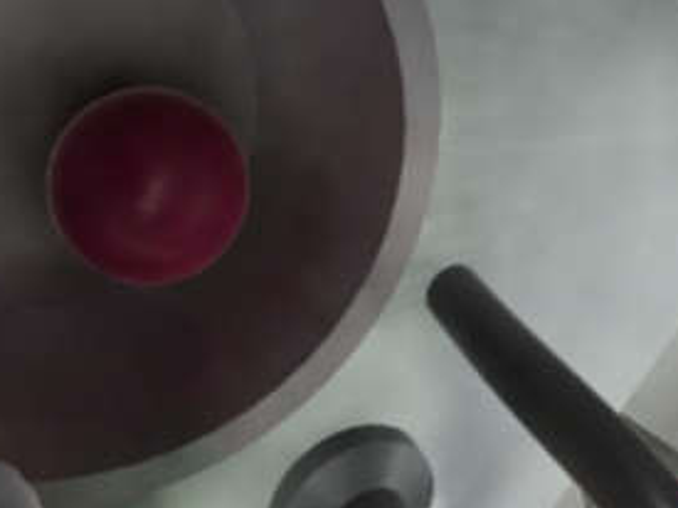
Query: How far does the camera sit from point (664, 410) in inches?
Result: 44.8 inches
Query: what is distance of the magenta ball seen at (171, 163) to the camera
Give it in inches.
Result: 7.3 inches
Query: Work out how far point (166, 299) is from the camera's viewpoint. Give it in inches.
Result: 9.4 inches
